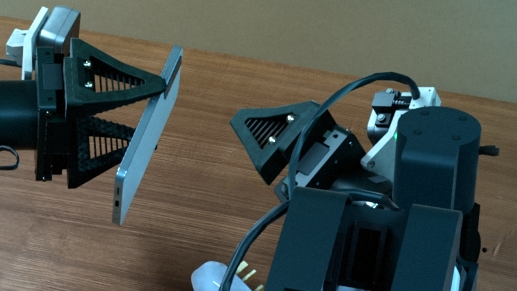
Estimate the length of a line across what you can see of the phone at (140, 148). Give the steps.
Real size ≈ 15.0 cm
Edges: (112, 214), (182, 52)
Apparent size = √((182 − 112)² + (214 − 52)²) = 176 px
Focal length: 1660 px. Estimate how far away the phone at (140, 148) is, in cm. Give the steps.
Depth = focal length × real size / apparent size = 1660 × 15.0 / 176 = 141.5 cm
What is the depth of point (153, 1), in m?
1.72
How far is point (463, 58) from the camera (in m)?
1.64
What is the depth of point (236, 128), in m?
1.24
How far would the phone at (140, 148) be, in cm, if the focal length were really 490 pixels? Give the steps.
Depth = focal length × real size / apparent size = 490 × 15.0 / 176 = 41.8 cm
